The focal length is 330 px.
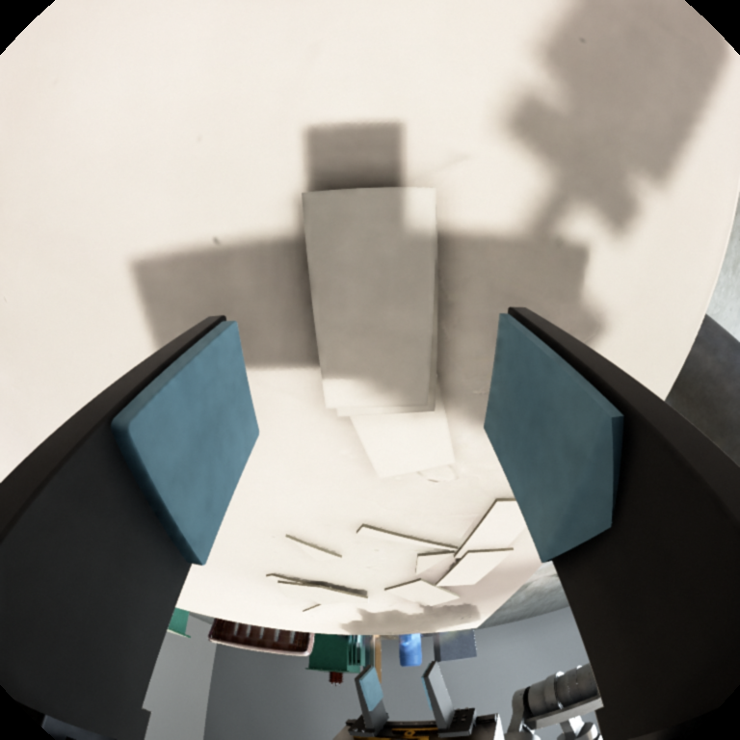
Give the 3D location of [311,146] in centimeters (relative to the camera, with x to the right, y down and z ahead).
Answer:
(-1.6, -6.1, 7.7)

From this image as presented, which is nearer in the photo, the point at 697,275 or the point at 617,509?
the point at 617,509

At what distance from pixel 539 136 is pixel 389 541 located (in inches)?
8.56

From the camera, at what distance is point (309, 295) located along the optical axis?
0.103 metres

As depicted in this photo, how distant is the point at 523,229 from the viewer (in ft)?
0.294

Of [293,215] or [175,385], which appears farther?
[293,215]

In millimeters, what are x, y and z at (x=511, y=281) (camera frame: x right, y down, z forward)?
(46, -29, 100)

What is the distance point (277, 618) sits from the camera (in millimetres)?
309

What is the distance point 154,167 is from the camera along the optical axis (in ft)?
0.248

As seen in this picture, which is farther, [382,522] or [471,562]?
[471,562]

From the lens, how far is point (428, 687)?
0.179 meters

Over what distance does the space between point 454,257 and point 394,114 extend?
4.6cm

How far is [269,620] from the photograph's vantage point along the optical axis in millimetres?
318

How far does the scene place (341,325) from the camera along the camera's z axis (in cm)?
10.1

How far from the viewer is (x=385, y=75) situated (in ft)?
0.213

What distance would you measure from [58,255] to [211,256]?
0.076 metres

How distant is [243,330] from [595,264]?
0.126m
